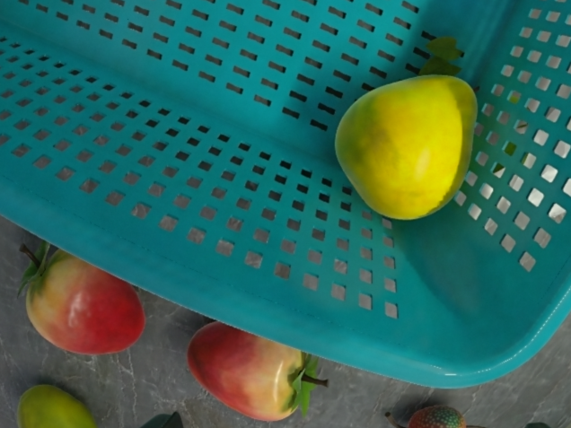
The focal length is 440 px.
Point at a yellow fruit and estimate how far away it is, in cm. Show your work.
Location: (412, 171)
Opposite edges: (382, 86), (461, 183)
Size in the image = sqrt((461 - 382)^2 + (183 - 86)^2) = 125 px
True size ≈ 5.2 cm
Depth = focal length * true size / size in the image = 440 * 5.2 / 125 = 18.3 cm
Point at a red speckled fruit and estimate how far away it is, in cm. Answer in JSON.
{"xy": [434, 421], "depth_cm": 25.8}
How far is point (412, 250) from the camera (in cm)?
19.3
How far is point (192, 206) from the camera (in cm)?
15.2
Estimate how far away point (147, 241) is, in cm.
12.8
